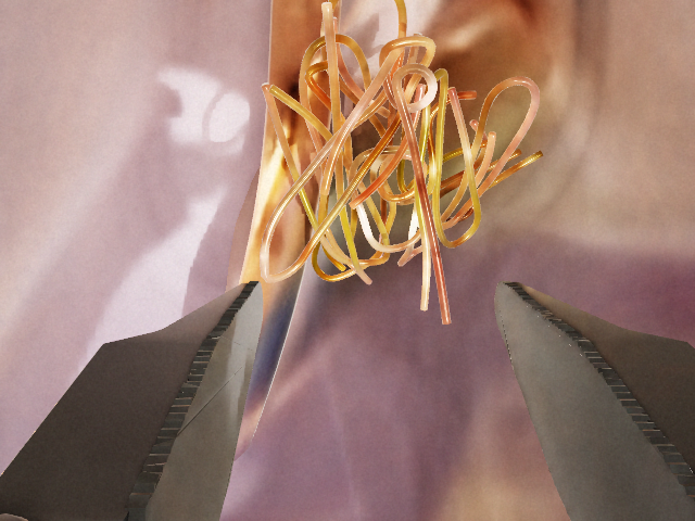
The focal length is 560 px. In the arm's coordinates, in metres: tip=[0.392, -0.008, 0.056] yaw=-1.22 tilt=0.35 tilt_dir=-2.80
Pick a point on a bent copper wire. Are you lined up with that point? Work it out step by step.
Bent copper wire: pixel (399, 99)
Going straight down, the gripper lands at: (367, 87)
Gap right in the image ≈ 0.004 m
Gap up in the image ≈ 0.024 m (measured parallel to the ground, though from here the point appears below the landing spot)
Image right, in the arm's axes = (cos(yaw), sin(yaw)) = (cos(-1.22), sin(-1.22)) = (0.344, -0.939)
Image up, in the arm's axes = (-sin(yaw), cos(yaw)) = (0.939, 0.344)
Move = gap right · image right + gap up · image up = 0.004 · (0.344, -0.939) + 0.024 · (0.939, 0.344) = (0.024, 0.004) m
Goal = tip + move = (0.392, -0.008) + (0.024, 0.004) = (0.416, -0.004) m
Distance to move = √(0.024² + 0.004²) = 0.024 m
Lined up (within 0.02 m)? 0.024 ≥ 0.02, so no
